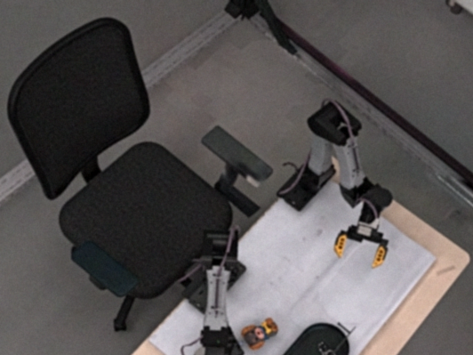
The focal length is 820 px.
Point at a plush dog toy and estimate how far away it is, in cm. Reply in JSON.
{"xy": [263, 331], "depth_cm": 238.7}
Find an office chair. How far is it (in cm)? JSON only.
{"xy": [136, 202], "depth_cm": 281.3}
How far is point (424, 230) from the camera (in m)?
2.642
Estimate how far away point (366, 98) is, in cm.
353.5
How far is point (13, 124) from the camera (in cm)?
232.4
